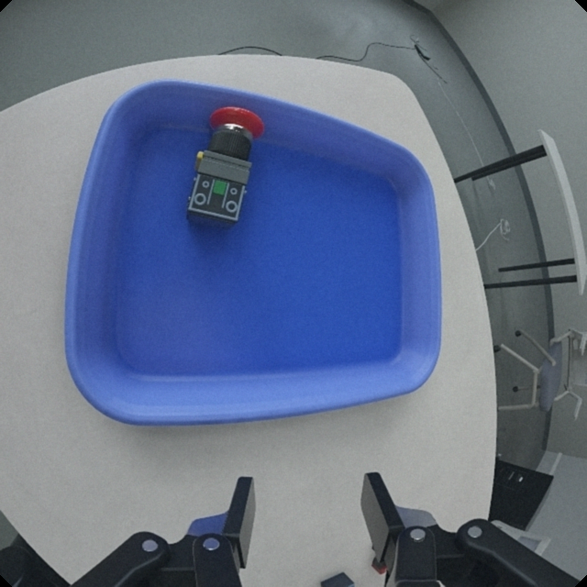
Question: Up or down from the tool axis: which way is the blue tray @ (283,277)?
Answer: up

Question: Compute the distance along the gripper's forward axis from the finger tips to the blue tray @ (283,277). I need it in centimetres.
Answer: approx. 9.6 centimetres

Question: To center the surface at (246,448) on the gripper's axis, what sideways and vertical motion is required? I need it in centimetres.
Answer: left: 4.2 centimetres; down: 2.8 centimetres

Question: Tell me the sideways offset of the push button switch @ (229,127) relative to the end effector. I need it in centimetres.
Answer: left: 4.8 centimetres

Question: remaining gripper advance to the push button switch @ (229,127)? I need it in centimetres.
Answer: approx. 5.0 centimetres

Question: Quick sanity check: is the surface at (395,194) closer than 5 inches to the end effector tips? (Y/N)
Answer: N

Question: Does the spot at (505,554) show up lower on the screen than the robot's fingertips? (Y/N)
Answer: Y

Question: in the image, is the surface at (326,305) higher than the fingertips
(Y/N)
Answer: Y

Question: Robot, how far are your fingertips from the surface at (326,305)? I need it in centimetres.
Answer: approx. 13.6 centimetres

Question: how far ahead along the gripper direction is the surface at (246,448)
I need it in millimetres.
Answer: approx. 79 millimetres

